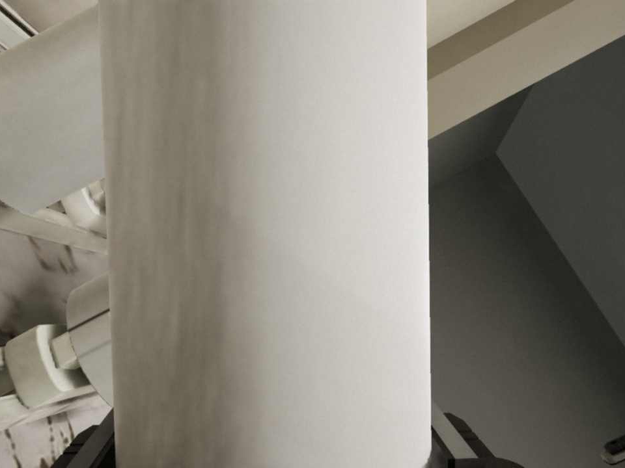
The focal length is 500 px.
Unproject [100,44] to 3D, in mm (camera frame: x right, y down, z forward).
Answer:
(-44, -40, 102)

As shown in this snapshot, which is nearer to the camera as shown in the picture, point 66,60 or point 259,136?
point 259,136

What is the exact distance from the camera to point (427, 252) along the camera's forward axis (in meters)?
0.109

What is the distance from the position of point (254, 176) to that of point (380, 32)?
3.6cm

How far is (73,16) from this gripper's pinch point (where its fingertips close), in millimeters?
209

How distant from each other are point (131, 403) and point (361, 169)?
0.208ft

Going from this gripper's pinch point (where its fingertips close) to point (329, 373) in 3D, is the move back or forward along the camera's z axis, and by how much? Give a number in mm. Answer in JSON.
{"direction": "back", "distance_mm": 57}

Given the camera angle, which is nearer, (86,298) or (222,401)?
(222,401)

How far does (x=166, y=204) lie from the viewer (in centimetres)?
8.7

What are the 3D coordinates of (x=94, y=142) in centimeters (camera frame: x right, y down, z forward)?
(-10.3, -4.4, 23.0)

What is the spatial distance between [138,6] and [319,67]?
0.035 m

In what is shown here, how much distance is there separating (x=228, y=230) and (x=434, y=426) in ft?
0.247

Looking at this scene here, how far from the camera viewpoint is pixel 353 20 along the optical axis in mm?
87

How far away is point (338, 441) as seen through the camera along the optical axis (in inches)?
3.49

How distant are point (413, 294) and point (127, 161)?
0.061 metres

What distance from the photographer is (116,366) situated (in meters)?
0.101

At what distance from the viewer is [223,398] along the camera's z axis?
0.086m

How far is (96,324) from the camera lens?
0.228 m

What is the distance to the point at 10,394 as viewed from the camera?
226 mm

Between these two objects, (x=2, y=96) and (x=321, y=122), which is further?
(x=2, y=96)

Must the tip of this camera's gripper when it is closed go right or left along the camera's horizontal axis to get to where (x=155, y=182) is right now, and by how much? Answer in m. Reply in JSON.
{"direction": "left", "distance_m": 0.017}

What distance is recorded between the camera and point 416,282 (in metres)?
0.101

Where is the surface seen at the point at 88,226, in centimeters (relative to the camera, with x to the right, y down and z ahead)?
(-16.6, -0.6, 36.0)

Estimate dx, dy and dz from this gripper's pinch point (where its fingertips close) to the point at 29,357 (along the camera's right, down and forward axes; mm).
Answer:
(-118, 0, 77)
